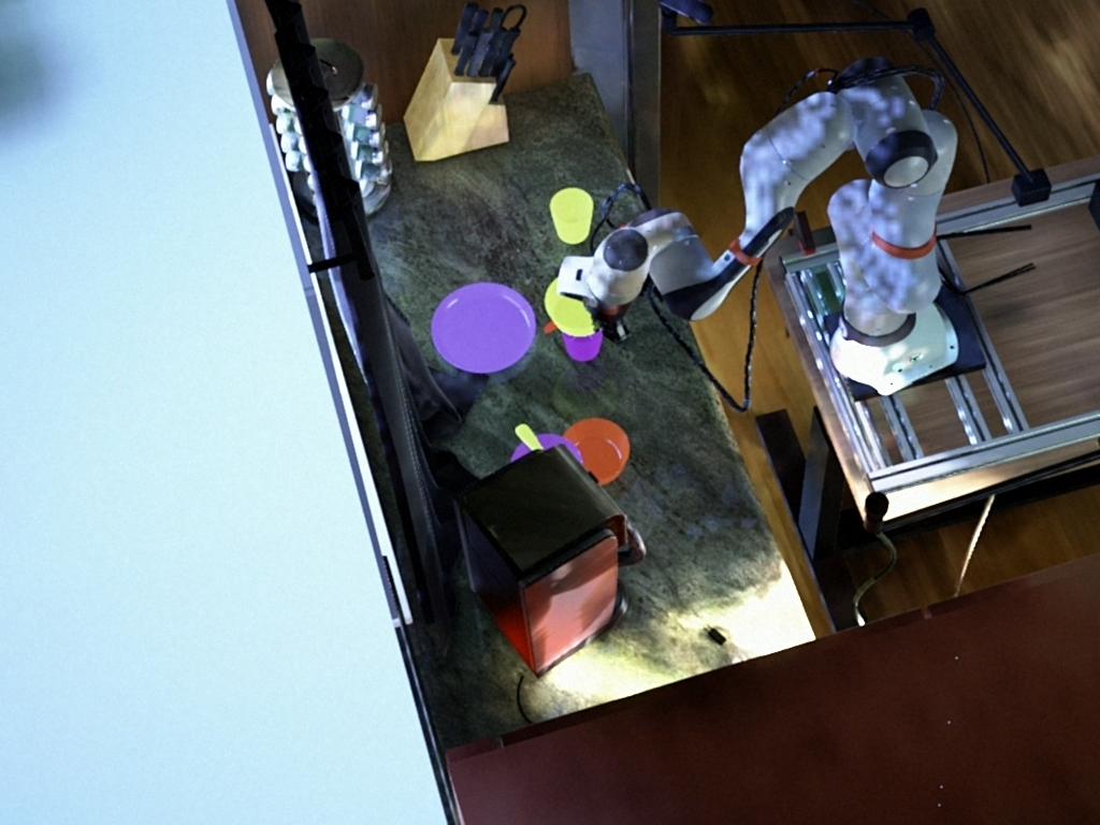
The purple plate located at (464, 334) — how wide is it in reality?
[A] 0.11 m
[B] 0.19 m

[B] 0.19 m

What distance is the purple plate located at (464, 334) from the camera at?
[A] 7.27 m
[B] 2.08 m
[C] 3.89 m
[D] 1.11 m

[C] 3.89 m

Camera distance of the coffee maker located at (558, 548)?
[A] 3.27 m
[B] 5.99 m

[A] 3.27 m

